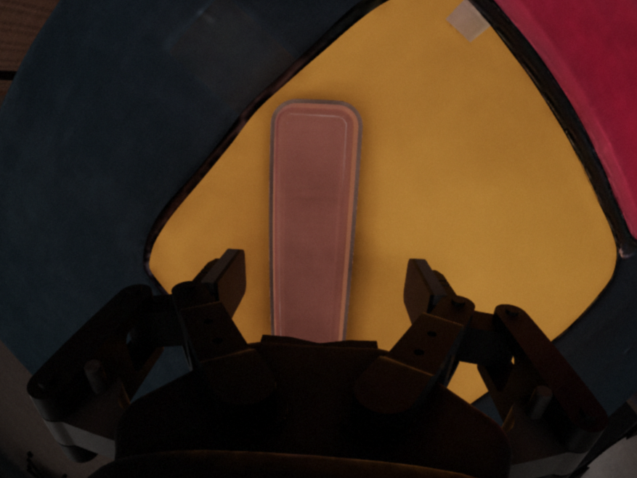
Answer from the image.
Operator: How far off is the spot at (462, 181) from whoever took this picture?
Robot: 0.196 m
Operator: What's the camera depth reading for the pink case seen at (317, 185)?
Robot: 0.176 m
Operator: Which of the spot at (274, 182) and the spot at (471, 293) is the camera farther from?
Robot: The spot at (471, 293)
